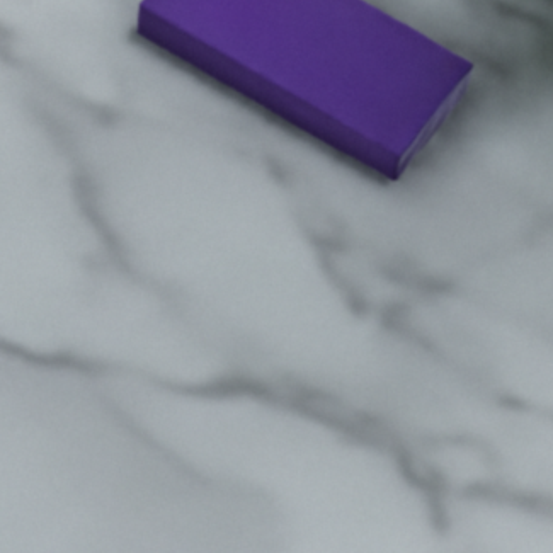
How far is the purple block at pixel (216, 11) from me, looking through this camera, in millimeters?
722 millimeters
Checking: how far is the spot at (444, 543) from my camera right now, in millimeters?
687 millimeters
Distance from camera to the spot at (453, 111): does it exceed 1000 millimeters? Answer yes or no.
no
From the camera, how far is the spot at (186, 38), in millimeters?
721 millimeters
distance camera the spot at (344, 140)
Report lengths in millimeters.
717 millimeters
